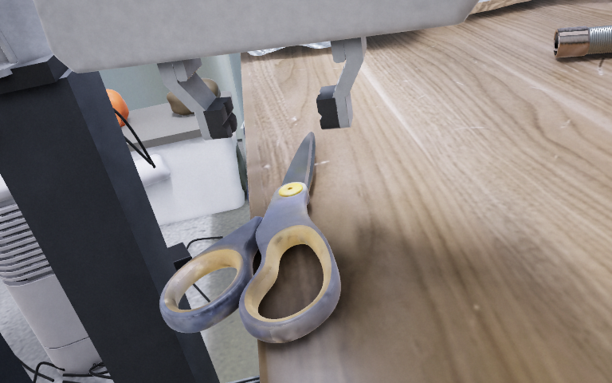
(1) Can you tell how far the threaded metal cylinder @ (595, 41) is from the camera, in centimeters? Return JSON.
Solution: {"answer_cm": 40.2}
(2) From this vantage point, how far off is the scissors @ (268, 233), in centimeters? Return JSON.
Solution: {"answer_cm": 26.0}
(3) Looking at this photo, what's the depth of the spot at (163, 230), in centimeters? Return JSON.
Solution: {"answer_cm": 197.2}
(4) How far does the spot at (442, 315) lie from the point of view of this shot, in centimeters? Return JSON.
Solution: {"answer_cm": 20.8}
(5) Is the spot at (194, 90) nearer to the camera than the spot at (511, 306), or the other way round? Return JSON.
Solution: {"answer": "spot at (511, 306)"}
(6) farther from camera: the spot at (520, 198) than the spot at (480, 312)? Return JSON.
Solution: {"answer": true}
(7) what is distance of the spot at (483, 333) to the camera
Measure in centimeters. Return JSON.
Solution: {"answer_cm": 19.7}
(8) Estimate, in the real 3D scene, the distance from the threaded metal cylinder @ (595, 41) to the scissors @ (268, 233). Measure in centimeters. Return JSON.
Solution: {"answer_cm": 31.6}
